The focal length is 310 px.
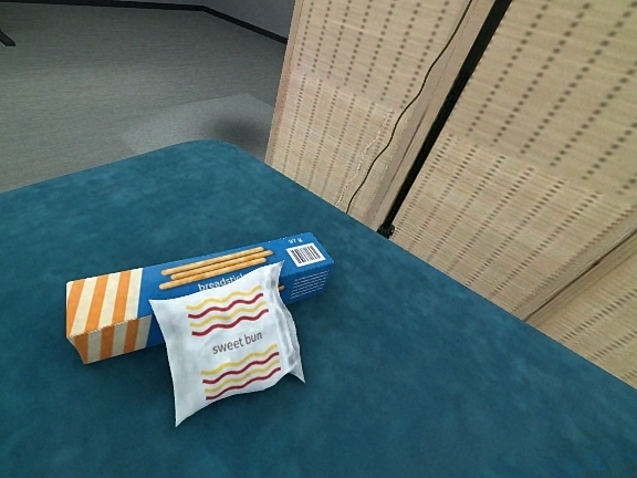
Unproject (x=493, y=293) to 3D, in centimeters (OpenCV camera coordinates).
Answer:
(46.9, 15.2, 92.4)

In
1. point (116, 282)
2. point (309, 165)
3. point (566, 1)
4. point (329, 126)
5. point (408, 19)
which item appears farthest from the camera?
point (309, 165)

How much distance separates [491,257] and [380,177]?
0.37 metres

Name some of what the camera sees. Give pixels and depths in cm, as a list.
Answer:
- white snack bag (256,342): 21.7 cm
- rectangular panel (487,34): 51.4 cm

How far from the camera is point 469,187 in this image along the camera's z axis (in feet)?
2.78

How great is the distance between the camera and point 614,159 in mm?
674

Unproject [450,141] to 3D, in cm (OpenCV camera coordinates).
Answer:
(32.0, -24.4, 82.7)

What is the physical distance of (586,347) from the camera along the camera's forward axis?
32.69 inches

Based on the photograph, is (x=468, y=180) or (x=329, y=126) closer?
(x=468, y=180)

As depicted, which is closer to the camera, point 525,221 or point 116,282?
point 116,282

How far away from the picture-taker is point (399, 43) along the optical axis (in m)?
0.79

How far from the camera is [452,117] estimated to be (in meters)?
0.80

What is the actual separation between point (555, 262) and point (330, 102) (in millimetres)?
714

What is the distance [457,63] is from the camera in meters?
0.75

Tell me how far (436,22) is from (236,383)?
0.85 meters

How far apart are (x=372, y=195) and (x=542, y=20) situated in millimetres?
529

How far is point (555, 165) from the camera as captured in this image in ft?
2.39

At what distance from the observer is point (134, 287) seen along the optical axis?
0.22 metres
